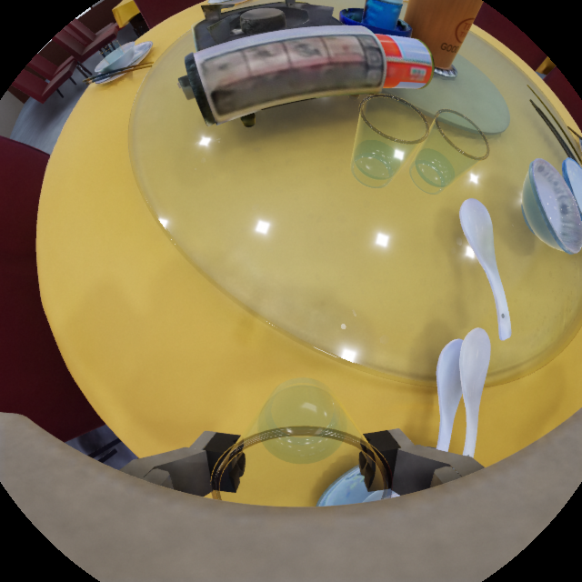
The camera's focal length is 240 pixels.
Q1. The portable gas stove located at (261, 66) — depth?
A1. Estimated at 133 millimeters.

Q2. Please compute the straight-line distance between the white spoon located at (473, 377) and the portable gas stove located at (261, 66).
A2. Estimated: 313 millimeters.

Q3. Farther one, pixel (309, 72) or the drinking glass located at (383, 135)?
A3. I'd go with pixel (309, 72).

